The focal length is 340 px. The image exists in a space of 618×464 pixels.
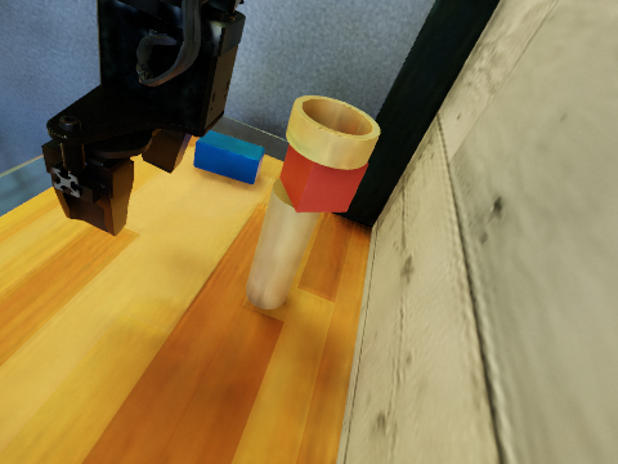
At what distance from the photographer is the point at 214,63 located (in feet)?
0.41

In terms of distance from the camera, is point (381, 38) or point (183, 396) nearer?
point (183, 396)

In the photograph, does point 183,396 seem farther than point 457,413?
Yes

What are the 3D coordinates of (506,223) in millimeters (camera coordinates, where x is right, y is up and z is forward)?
(62, 3, 105)

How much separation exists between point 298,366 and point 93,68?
1.527 feet

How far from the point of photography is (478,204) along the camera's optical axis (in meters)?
0.13

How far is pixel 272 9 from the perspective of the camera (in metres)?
0.36

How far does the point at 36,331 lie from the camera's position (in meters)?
0.17

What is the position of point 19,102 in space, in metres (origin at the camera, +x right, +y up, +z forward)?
(-0.436, 0.195, 0.501)

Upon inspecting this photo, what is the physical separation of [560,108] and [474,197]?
42mm

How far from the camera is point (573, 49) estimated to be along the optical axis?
0.11 m

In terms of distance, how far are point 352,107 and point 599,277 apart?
0.12 meters

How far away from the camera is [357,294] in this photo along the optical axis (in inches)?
10.19

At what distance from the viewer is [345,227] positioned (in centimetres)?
31.7

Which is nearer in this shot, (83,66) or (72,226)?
(72,226)

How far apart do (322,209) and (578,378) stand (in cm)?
12.2

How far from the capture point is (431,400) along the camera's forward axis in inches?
4.20
